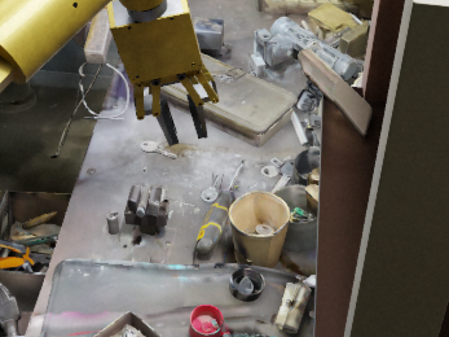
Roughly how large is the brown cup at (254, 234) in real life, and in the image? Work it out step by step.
Physical size ≈ 8.5 cm
Opposite edges: (247, 260), (266, 192)
Apparent size = sqrt((266 - 247)^2 + (260 - 192)^2) = 71 px
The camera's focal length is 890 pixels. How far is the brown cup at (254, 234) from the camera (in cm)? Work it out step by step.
Distance = focal length * physical size / apparent size = 890 * 8.5 / 71 = 106.5 cm
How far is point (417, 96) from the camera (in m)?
0.383
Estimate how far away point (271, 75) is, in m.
1.390
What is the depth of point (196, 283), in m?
1.046
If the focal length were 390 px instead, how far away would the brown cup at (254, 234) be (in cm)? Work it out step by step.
Distance = focal length * physical size / apparent size = 390 * 8.5 / 71 = 46.7 cm
